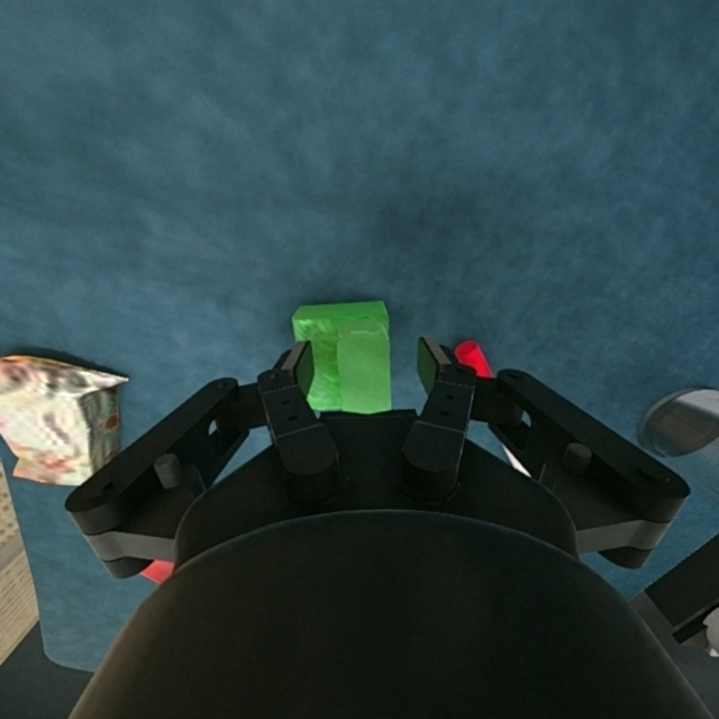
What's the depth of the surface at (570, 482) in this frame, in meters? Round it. 0.07 meters
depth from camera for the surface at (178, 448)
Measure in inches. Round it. 3 inches
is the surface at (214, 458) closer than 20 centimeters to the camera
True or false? true
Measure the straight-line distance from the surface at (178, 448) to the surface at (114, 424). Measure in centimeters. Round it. 22 centimeters
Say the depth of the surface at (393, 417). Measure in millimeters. 87 millimeters
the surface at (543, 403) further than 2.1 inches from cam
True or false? true
